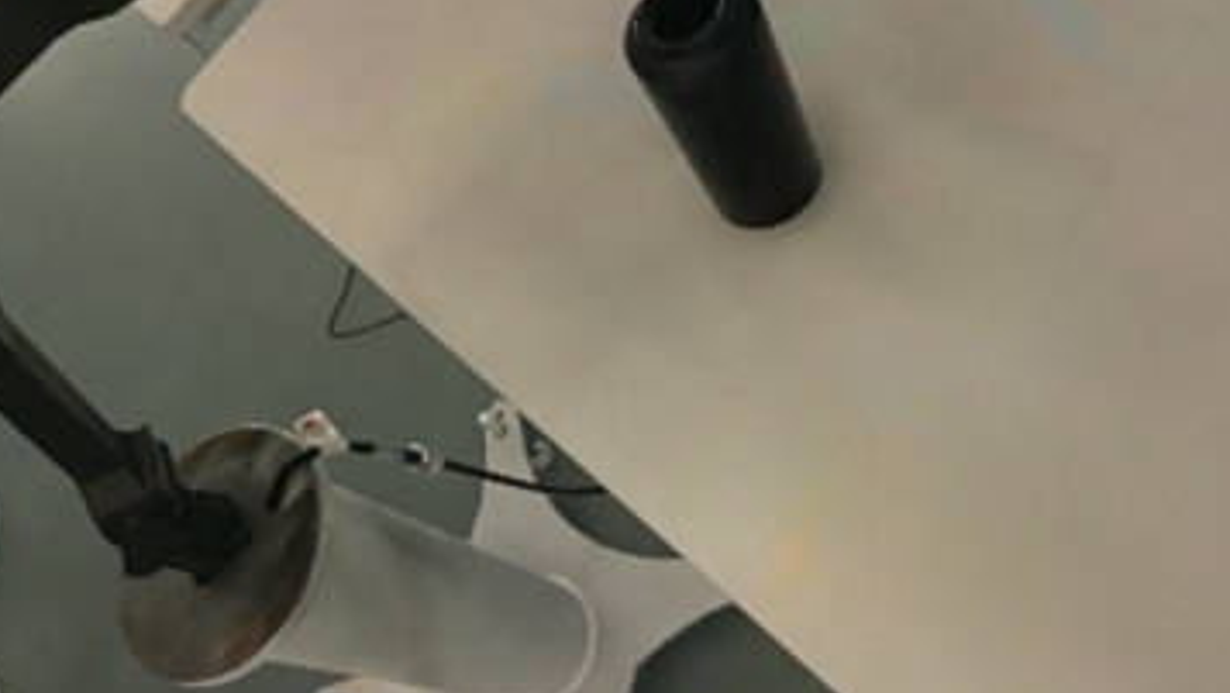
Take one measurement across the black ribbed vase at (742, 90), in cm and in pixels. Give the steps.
Real size ≈ 8.8 cm
Edge pixels: (668, 128), (786, 69)
Size in pixels = √((786 - 668)² + (128 - 69)²) = 132 px
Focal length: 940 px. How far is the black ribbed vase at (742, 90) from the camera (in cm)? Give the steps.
Distance from the camera = focal length · real size / size in pixels = 940 · 8.8 / 132 = 62.7 cm
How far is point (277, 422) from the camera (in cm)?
193.6
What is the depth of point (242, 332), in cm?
208.3
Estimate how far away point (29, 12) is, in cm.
46.6
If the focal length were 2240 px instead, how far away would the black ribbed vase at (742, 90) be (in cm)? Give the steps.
Distance from the camera = focal length · real size / size in pixels = 2240 · 8.8 / 132 = 149.3 cm
